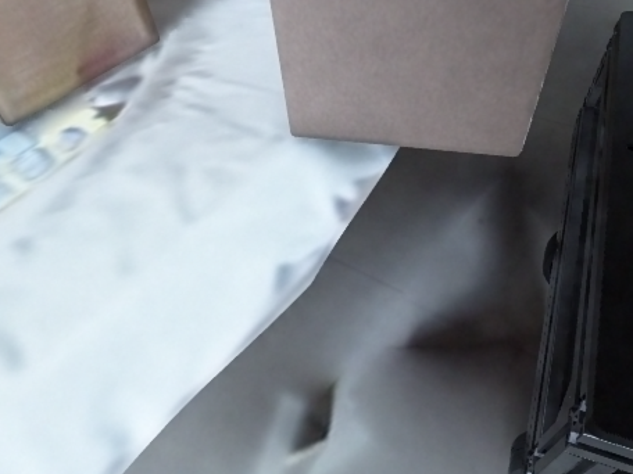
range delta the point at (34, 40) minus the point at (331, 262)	-53.6 centimeters
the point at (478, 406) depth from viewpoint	59.1 centimeters
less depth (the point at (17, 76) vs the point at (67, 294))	the point at (67, 294)
